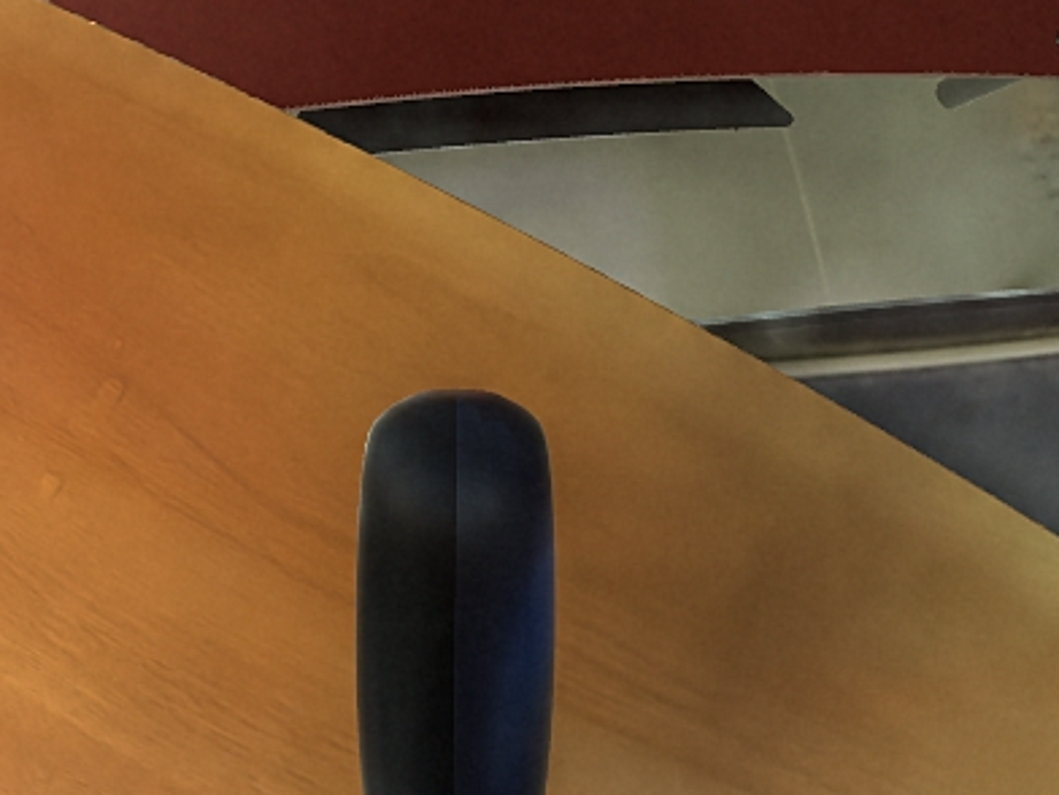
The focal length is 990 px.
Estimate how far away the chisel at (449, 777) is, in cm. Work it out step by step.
Real size ≈ 2.9 cm
Edge pixels: (362, 777), (548, 777)
Apparent size = 548 - 362 = 186 px
Depth = focal length * real size / apparent size = 990 * 2.9 / 186 = 15.4 cm
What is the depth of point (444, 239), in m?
0.216
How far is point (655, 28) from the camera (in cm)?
41.2
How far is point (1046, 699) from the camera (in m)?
0.222
